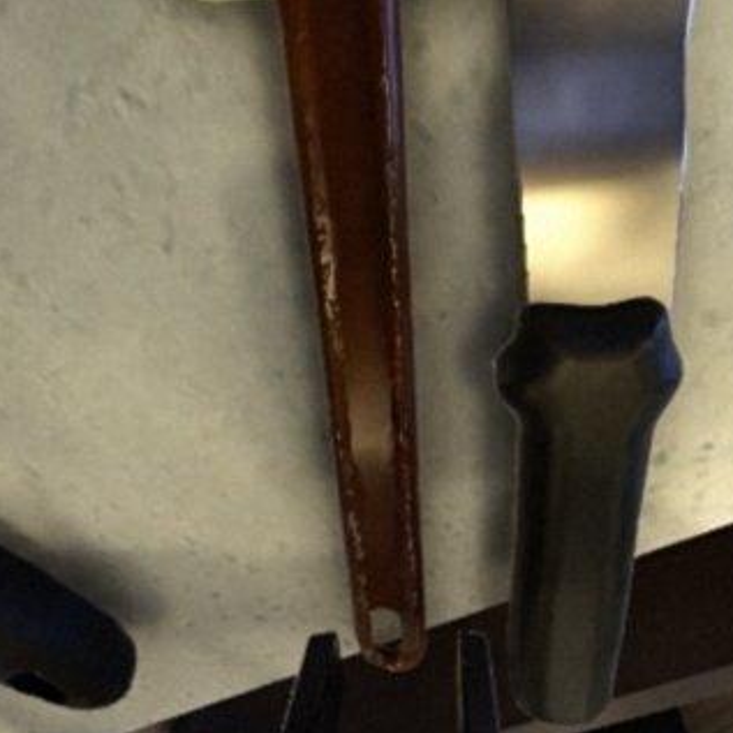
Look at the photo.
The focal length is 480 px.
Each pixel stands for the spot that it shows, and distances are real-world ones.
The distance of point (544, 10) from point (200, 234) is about 2.8 inches.
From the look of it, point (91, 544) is 5.5 inches from the camera.
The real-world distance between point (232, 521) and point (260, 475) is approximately 0.7 inches.
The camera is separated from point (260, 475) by 4.8 inches.
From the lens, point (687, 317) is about 3.6 inches away.
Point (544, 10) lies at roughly 3.0 inches from the camera.
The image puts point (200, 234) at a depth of 3.9 inches.
